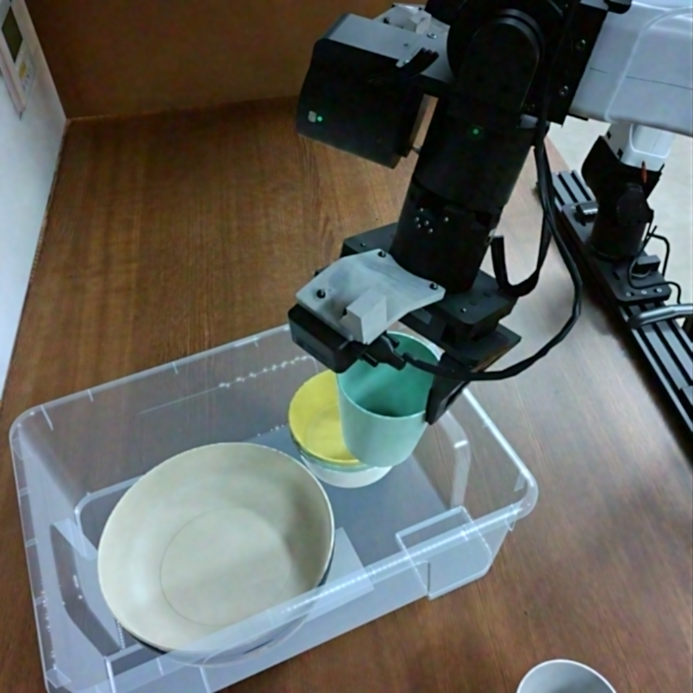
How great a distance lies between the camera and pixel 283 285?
3.134 feet

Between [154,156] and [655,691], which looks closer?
[655,691]

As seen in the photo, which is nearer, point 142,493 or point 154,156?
point 142,493

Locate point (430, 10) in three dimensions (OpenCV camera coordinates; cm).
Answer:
(7.8, -31.4, 67.6)

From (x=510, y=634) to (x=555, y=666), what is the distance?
3.78 inches

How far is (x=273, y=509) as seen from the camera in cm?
68.6

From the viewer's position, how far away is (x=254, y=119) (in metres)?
1.258

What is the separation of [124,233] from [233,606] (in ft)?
2.029

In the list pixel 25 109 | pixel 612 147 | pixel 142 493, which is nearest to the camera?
pixel 142 493

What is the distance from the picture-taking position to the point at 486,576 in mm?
668

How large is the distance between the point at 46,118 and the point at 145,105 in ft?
0.607

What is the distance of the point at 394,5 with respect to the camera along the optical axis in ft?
2.256

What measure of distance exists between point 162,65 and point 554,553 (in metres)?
1.011

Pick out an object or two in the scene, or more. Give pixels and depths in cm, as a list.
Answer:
- white bowl (327, 477): 70.5 cm

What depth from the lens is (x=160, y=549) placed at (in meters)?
0.663

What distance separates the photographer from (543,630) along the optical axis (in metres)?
0.632

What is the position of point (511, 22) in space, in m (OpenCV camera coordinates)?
(0.071, -0.140, 0.312)

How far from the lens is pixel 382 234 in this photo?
0.475m
